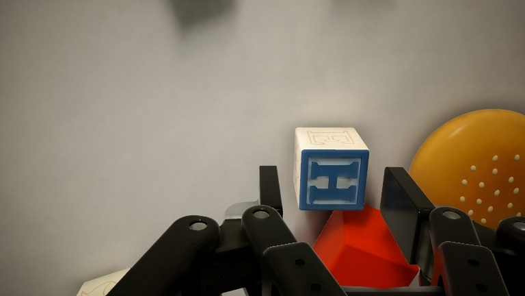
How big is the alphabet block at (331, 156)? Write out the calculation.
Actual size ≈ 4.0 cm
Endpoints: (331, 127), (331, 210)
Size in the image = 210 − 127 = 83 px
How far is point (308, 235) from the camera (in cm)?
22.7
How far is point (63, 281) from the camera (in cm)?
23.7
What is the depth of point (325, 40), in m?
0.19
